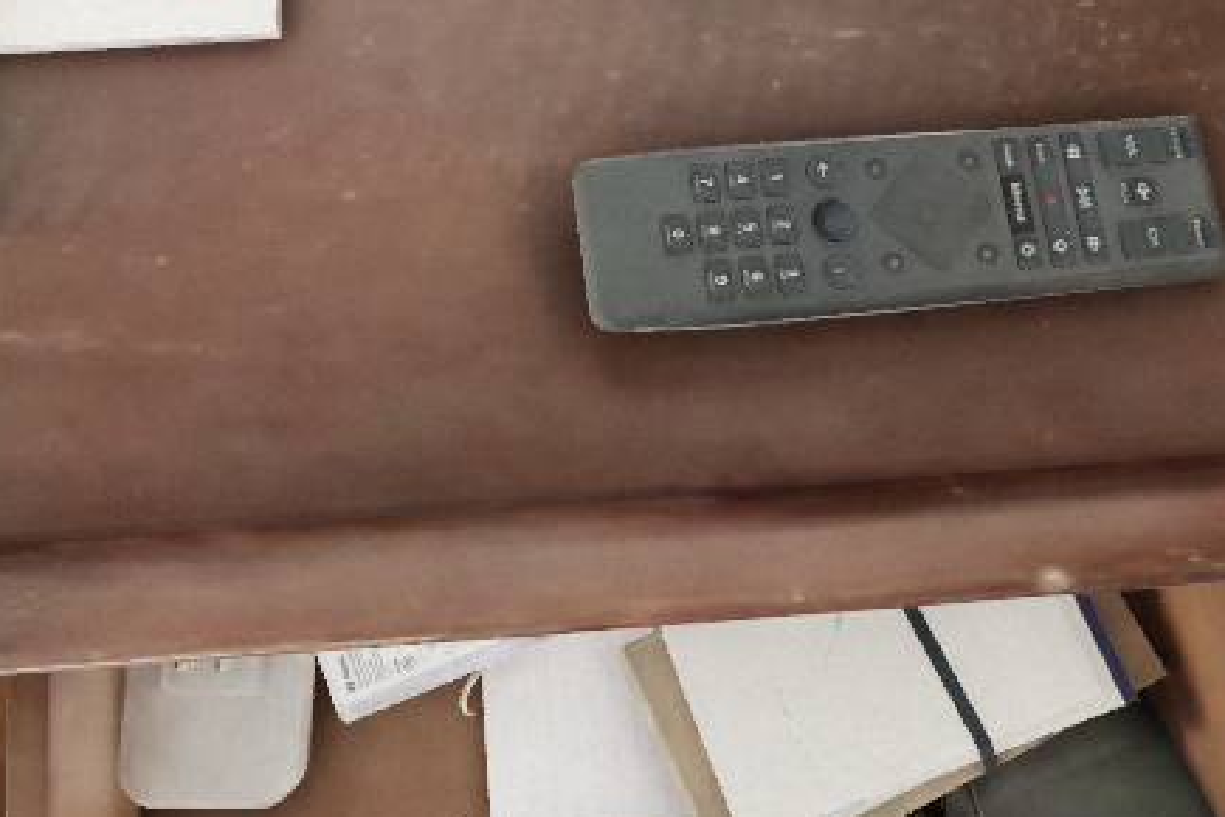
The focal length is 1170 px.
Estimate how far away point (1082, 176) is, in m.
0.31
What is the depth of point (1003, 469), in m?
0.32
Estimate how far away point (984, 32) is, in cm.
34.3
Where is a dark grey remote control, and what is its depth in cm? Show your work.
Position in the image: (854, 201)
Edge pixels: (580, 248), (1216, 195)
Size in the image = √((1216 − 580)² + (248 − 195)²) = 638 px
Actual size ≈ 17.3 cm
Depth = focal length × actual size / size in the image = 1170 × 17.3 / 638 = 31.7 cm
